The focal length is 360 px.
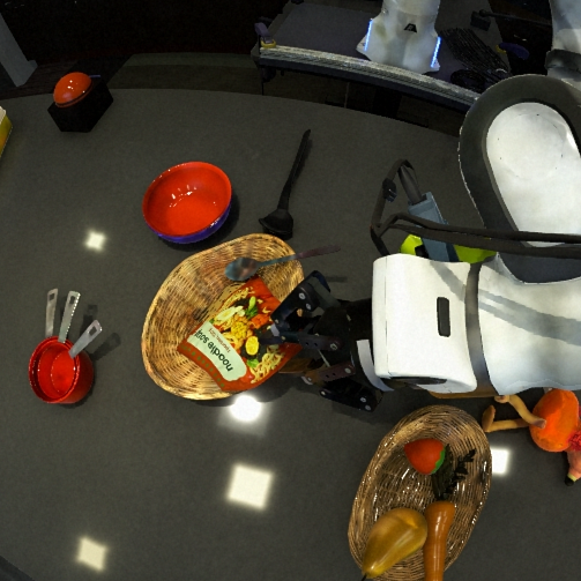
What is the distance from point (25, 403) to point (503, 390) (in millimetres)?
600

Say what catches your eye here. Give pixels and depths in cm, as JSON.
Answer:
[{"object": "yellow pear", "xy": [386, 549], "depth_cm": 30.7}, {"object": "measuring cup", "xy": [57, 359], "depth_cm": 44.8}]

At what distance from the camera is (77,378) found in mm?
406

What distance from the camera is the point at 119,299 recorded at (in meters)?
0.50

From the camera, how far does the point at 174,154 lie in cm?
59.8

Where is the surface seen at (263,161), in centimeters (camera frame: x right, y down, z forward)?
(-4.4, -21.9, 58.6)

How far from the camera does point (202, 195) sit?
0.55 m

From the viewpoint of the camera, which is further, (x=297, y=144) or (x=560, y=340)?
(x=297, y=144)

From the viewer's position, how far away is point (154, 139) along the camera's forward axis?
616 mm

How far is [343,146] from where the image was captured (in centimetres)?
59.9

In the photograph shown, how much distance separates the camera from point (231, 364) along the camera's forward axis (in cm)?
38.6

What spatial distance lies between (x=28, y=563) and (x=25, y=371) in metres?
0.31

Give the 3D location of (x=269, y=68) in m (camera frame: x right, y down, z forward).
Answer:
(-0.043, -0.483, 0.686)

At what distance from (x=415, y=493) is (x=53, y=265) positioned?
64.7 cm

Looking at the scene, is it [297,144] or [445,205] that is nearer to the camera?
[445,205]

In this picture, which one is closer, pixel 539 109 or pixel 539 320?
pixel 539 109

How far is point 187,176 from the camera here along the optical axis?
1.777 ft

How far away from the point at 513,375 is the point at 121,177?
0.65 meters
